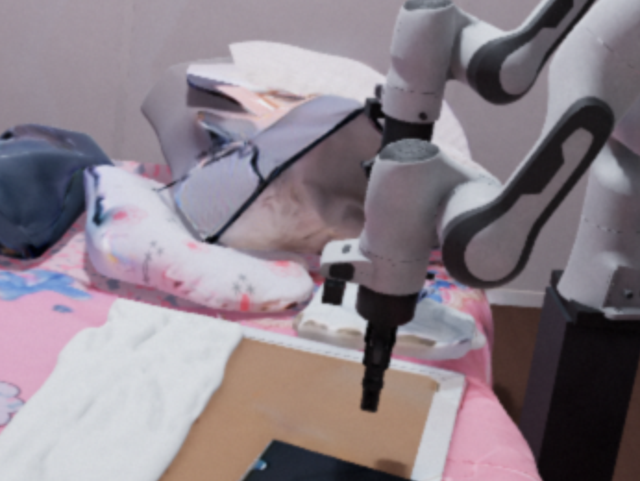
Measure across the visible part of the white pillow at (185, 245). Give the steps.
Real size: about 39.6 cm
Edge pixels: (87, 213), (314, 289)
Size in the image = sqrt((314 - 87)^2 + (289 - 213)^2) = 239 px
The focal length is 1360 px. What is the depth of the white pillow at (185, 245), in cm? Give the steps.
Depth = focal length * real size / size in the image = 1360 * 39.6 / 239 = 225.3 cm
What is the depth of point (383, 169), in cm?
159.5
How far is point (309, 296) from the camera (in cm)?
224.4
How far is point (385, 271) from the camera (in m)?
1.626
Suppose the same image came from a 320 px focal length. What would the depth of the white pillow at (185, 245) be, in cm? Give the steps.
Depth = focal length * real size / size in the image = 320 * 39.6 / 239 = 53.0 cm
